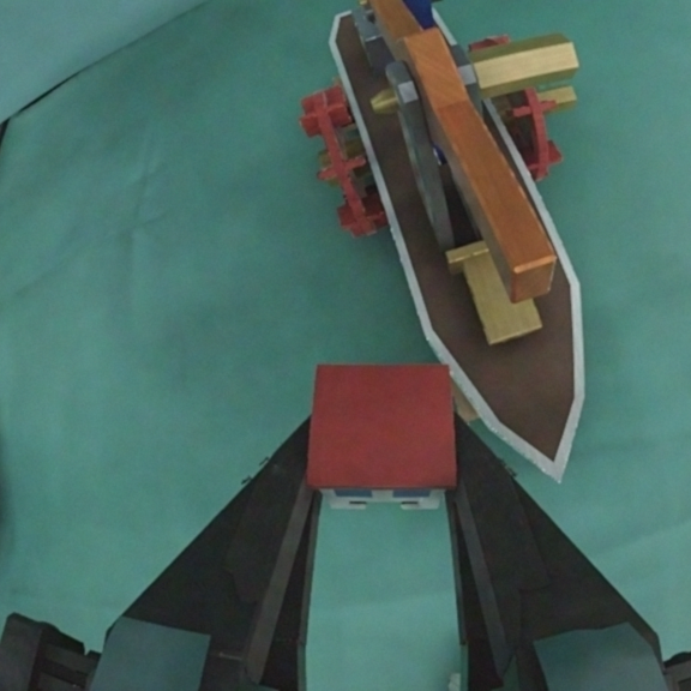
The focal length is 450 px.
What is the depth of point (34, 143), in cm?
31.7
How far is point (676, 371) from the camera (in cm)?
18.0
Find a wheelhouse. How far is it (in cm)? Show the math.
Pixel: (402, 433)
Edge pixels: (309, 436), (454, 436)
Apparent size = 454 - 309 = 145 px
Physical size ≈ 3.3 cm
Depth = focal length * physical size / apparent size = 450 * 3.3 / 145 = 10.2 cm
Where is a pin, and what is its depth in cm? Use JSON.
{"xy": [553, 54], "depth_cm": 8.6}
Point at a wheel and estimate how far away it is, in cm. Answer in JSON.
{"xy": [338, 169], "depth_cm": 15.6}
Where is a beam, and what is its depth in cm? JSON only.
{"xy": [502, 209], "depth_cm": 7.3}
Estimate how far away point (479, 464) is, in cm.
9.7
